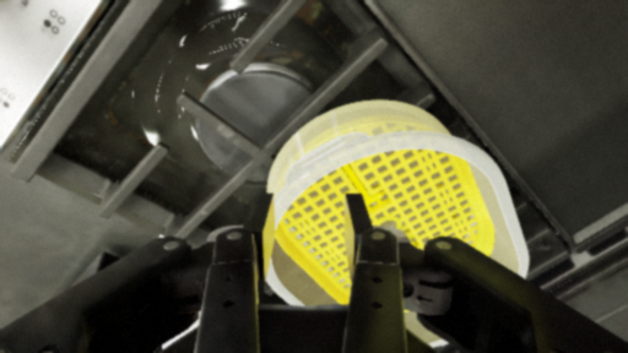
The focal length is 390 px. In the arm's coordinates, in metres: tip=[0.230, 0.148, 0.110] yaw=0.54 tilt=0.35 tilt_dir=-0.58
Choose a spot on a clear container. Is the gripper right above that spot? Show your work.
Clear container: pixel (331, 144)
Where the gripper would land: (275, 63)
Error right in the picture ≈ 0.022 m
Error up in the picture ≈ -0.003 m
Picture right, in the arm's axes = (cos(yaw), sin(yaw)) = (cos(0.54), sin(0.54)) = (0.858, 0.514)
Picture up, in the arm's axes = (-sin(yaw), cos(yaw)) = (-0.514, 0.858)
Move = error right × picture right + error up × picture up = 0.022 × (0.858, 0.514) + (-0.003) × (-0.514, 0.858) = (0.020, 0.009) m
Target = tip + move = (0.230, 0.148) + (0.020, 0.009) = (0.250, 0.157) m
Distance to move = √(0.020² + 0.009²) = 0.022 m
Lined up (within 0.02 m)? 0.022 ≥ 0.02, so no
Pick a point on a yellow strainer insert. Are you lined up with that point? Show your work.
Yellow strainer insert: pixel (306, 261)
Where the gripper would land: (275, 63)
Error right in the picture ≈ 0.011 m
Error up in the picture ≈ -0.147 m
Picture right, in the arm's axes = (cos(yaw), sin(yaw)) = (cos(0.54), sin(0.54)) = (0.858, 0.514)
Picture up, in the arm's axes = (-sin(yaw), cos(yaw)) = (-0.514, 0.858)
Move = error right × picture right + error up × picture up = 0.011 × (0.858, 0.514) + (-0.147) × (-0.514, 0.858) = (0.085, -0.120) m
Target = tip + move = (0.230, 0.148) + (0.085, -0.120) = (0.315, 0.028) m
Distance to move = √(0.085² + (-0.120)²) = 0.147 m
Lined up (within 0.02 m)? 0.147 ≥ 0.02, so no
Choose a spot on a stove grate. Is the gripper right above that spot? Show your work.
Stove grate: pixel (108, 189)
Where the gripper would land: (275, 63)
Error right in the picture ≈ -0.144 m
Error up in the picture ≈ -0.087 m
Picture right, in the arm's axes = (cos(yaw), sin(yaw)) = (cos(0.54), sin(0.54)) = (0.858, 0.514)
Picture up, in the arm's axes = (-sin(yaw), cos(yaw)) = (-0.514, 0.858)
Move = error right × picture right + error up × picture up = -0.144 × (0.858, 0.514) + (-0.087) × (-0.514, 0.858) = (-0.079, -0.149) m
Target = tip + move = (0.230, 0.148) + (-0.079, -0.149) = (0.151, -0.001) m
Distance to move = √((-0.079)² + (-0.149)²) = 0.169 m
Lined up (within 0.02 m)? 0.169 ≥ 0.02, so no
